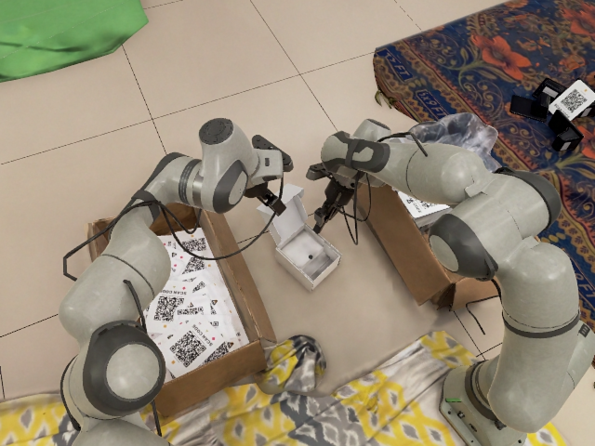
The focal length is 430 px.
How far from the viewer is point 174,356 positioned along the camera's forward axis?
1.09 meters

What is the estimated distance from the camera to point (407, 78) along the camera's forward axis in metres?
1.69

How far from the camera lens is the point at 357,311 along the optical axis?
122.5 centimetres

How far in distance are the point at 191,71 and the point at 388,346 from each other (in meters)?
1.23

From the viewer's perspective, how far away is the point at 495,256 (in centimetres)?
65.0

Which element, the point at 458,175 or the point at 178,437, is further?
the point at 178,437

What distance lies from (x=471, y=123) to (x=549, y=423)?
0.83 m

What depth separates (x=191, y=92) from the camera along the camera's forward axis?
1604 mm

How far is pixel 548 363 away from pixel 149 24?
5.960 feet

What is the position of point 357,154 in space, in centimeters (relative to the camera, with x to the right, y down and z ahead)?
(12.4, -14.1, 89.1)

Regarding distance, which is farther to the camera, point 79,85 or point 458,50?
point 458,50

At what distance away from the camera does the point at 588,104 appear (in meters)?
1.53

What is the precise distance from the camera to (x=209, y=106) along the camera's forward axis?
1575mm

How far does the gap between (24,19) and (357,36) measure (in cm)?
135.3

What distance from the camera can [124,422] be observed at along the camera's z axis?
0.60 meters

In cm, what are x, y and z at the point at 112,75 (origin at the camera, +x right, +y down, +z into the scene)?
(-69.7, -55.7, 162.6)

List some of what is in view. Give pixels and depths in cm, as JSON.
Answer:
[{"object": "white box", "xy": [291, 251], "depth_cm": 125.1}]

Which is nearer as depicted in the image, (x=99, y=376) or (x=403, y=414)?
(x=99, y=376)
